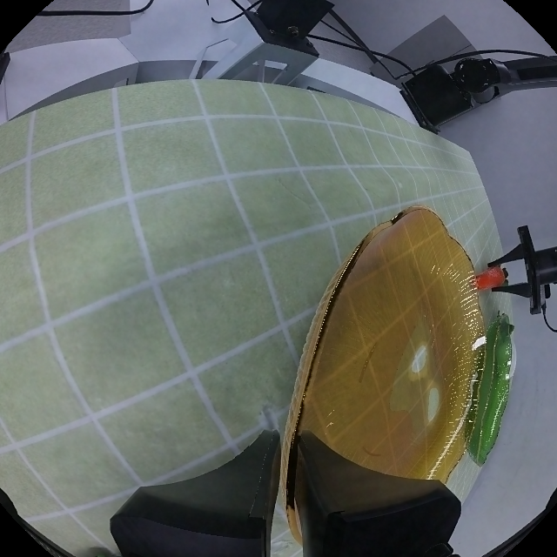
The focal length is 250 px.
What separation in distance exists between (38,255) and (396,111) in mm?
454

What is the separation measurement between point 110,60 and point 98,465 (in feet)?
1.086

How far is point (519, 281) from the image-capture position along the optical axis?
112.8cm

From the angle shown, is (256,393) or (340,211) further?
(340,211)

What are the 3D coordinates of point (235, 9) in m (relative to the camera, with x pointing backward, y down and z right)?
(-0.275, -0.543, -0.087)

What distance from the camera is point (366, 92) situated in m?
0.307

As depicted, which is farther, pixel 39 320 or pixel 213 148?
pixel 213 148

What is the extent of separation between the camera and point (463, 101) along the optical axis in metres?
0.241

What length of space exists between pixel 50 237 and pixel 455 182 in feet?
1.587

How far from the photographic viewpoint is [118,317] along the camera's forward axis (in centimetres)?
7.8

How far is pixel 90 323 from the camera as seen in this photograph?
72mm

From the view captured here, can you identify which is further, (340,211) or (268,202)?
(340,211)

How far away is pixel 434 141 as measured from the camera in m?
0.307

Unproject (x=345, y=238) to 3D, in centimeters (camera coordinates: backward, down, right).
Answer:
(-13.9, -2.4, 3.9)

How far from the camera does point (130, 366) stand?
78 millimetres

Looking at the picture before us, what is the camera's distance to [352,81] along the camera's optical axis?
0.310m

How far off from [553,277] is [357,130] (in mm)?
379
